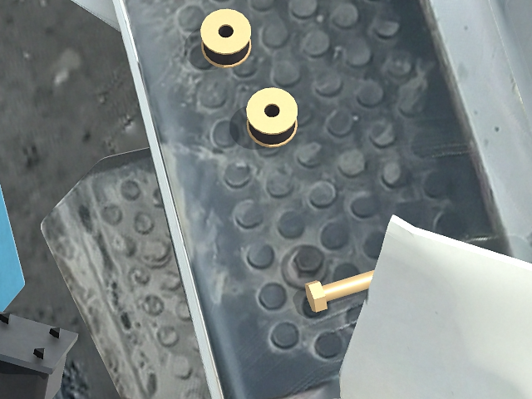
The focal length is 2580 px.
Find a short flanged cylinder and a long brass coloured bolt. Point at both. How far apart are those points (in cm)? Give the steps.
Short flanged cylinder: pixel (218, 46), depth ≈ 131.7 cm
Long brass coloured bolt: pixel (341, 288), depth ≈ 126.5 cm
Offset across the image ≈ 13.6 cm
Depth offset = 131.7 - 126.5 = 5.2 cm
Straight-line distance = √(offset across the image² + depth offset²) = √(13.6² + 5.2²) = 14.6 cm
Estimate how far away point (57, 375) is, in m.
0.770
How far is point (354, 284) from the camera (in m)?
1.266
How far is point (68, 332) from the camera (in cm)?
77.6
